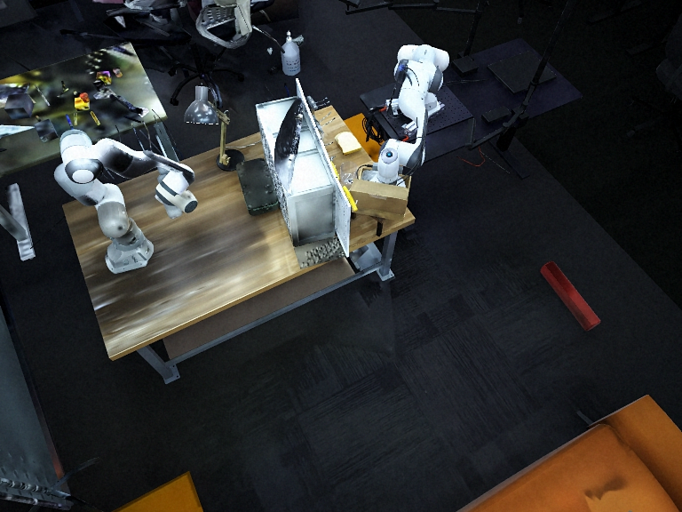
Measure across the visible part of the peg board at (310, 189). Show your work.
Real size ≈ 80.5 cm
Edges: (282, 98), (333, 260)
Apparent size = √((333 - 282)² + (260 - 98)²) = 170 px
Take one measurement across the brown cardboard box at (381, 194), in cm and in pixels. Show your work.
Real size ≈ 23.7 cm
Edges: (350, 189), (407, 199)
Apparent size = √((407 - 350)² + (199 - 189)²) = 58 px
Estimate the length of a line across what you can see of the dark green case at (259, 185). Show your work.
Real size ≈ 15.6 cm
Edges: (242, 190), (272, 182)
Apparent size = √((272 - 242)² + (190 - 182)²) = 31 px
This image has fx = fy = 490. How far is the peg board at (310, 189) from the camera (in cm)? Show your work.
Distance = focal length · real size / apparent size = 490 · 80.5 / 170 = 232.0 cm
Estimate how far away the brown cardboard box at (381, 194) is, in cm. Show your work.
Distance = focal length · real size / apparent size = 490 · 23.7 / 58 = 200.2 cm
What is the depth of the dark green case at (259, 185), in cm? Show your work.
Distance = focal length · real size / apparent size = 490 · 15.6 / 31 = 246.6 cm
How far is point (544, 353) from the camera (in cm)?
289.6
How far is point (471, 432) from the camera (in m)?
2.665
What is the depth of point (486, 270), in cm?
317.5
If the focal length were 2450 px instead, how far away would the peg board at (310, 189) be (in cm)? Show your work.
Distance = focal length · real size / apparent size = 2450 · 80.5 / 170 = 1160.1 cm
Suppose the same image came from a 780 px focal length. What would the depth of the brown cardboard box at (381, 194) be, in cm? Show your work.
Distance = focal length · real size / apparent size = 780 · 23.7 / 58 = 318.7 cm
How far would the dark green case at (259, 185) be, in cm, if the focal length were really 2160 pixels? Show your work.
Distance = focal length · real size / apparent size = 2160 · 15.6 / 31 = 1087.0 cm
